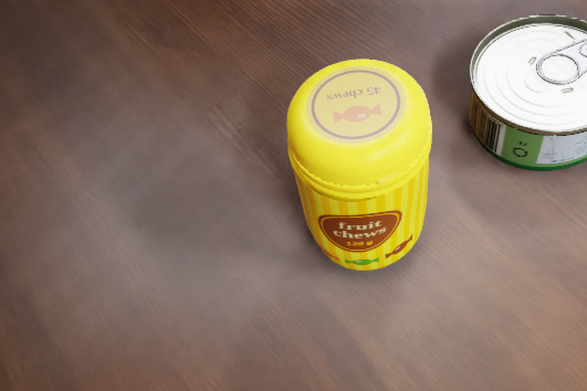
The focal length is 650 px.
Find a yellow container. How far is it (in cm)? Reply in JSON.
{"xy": [337, 154], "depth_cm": 23.3}
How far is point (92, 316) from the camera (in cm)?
32.2
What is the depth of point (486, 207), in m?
0.321
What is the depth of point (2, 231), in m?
0.358
